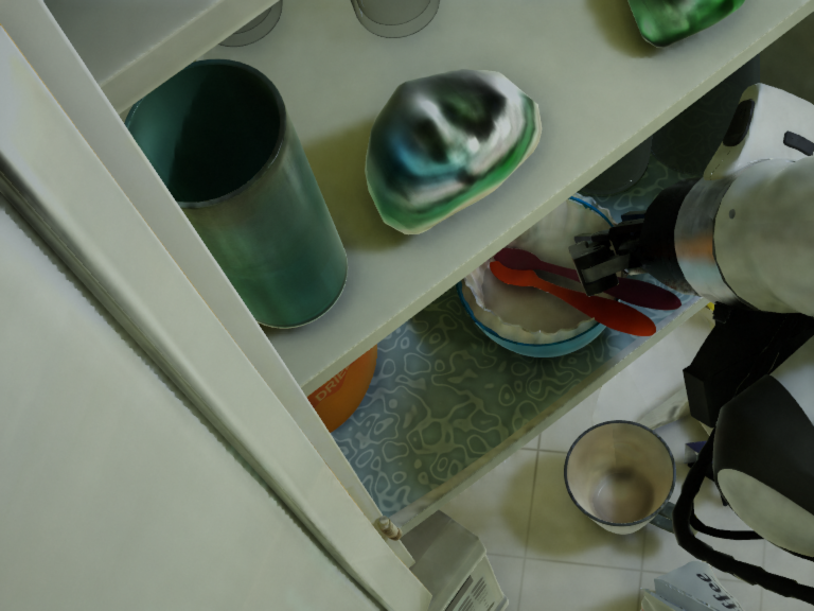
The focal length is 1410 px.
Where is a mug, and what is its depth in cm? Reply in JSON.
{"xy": [613, 469], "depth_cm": 134.0}
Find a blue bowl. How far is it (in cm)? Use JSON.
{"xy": [562, 345], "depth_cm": 97.8}
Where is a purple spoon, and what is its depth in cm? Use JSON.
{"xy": [639, 289], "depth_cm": 96.7}
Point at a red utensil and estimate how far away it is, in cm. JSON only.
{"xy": [637, 324], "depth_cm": 95.3}
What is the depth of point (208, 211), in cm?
59.5
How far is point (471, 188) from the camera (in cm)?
70.6
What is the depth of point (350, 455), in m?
1.018
